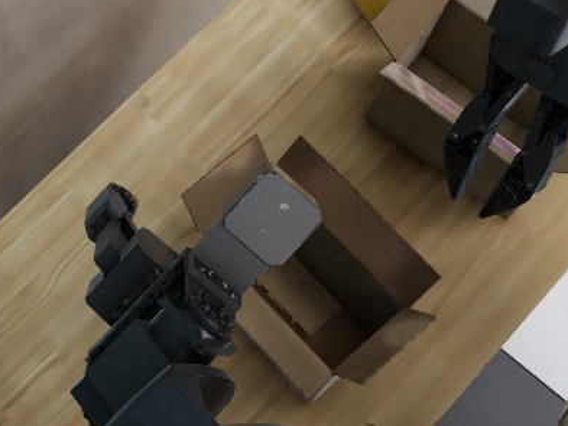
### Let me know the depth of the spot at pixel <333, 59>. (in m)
Roughly 1.26 m.

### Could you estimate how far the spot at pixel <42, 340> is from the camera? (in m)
Around 1.10 m.

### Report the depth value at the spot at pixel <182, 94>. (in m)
Around 1.22 m.

